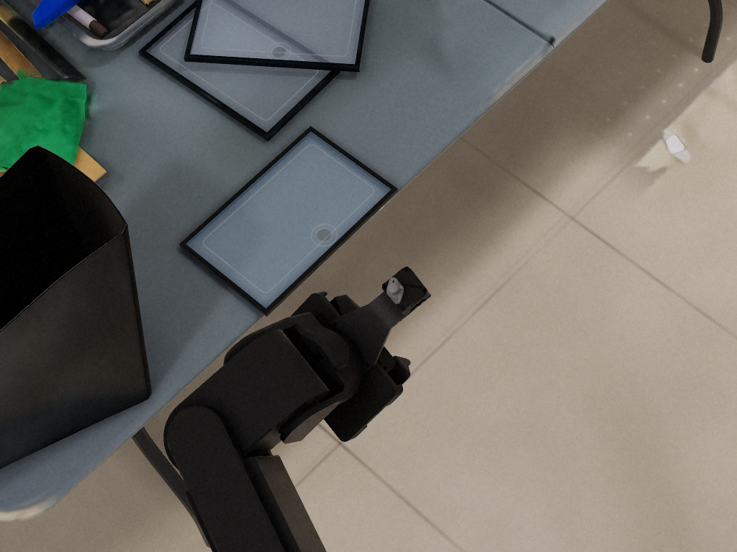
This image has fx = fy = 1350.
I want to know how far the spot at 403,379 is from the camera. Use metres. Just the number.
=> 1.04
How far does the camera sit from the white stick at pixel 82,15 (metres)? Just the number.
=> 1.82
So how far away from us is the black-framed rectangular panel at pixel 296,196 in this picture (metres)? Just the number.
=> 1.69
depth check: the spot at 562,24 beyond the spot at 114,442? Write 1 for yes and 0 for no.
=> 1
